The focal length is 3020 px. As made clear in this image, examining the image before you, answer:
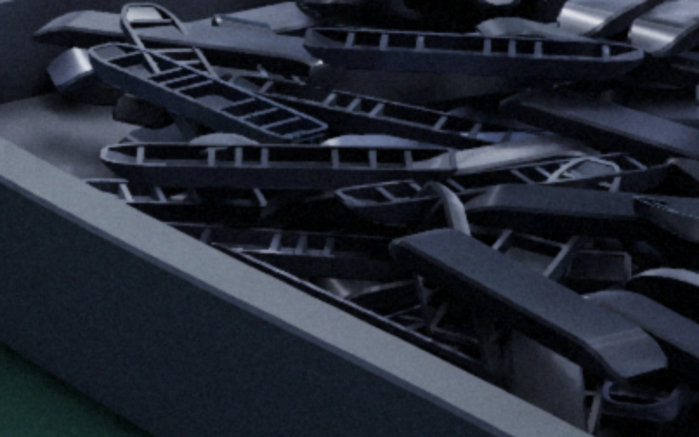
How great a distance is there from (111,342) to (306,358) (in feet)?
0.167

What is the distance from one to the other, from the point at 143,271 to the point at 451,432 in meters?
0.072

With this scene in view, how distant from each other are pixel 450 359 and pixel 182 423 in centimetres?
4.4

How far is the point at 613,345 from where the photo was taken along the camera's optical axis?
44.2cm

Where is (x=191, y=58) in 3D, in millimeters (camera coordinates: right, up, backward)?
(-30, 30, -564)

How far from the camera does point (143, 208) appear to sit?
20.85 inches

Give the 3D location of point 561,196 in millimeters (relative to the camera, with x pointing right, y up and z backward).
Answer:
(35, 4, -496)

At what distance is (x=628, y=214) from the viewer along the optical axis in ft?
1.606

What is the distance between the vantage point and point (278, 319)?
0.449m

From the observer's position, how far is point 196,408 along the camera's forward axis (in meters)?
0.470

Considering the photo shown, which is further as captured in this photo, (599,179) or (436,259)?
(599,179)

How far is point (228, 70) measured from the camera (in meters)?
0.576

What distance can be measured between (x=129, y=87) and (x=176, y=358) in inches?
3.54

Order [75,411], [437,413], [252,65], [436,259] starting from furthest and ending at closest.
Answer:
[252,65], [75,411], [436,259], [437,413]

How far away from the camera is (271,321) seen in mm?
450

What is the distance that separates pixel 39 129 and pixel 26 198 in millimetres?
90

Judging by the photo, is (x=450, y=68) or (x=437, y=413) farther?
(x=450, y=68)

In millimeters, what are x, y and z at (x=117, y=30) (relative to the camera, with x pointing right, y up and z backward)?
(-44, 36, -570)

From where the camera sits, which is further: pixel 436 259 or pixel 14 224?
pixel 14 224

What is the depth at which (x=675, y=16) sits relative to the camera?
21.75 inches

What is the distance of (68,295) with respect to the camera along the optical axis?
0.492 m

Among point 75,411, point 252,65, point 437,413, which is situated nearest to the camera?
point 437,413

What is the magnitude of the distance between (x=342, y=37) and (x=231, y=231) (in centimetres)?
5.0
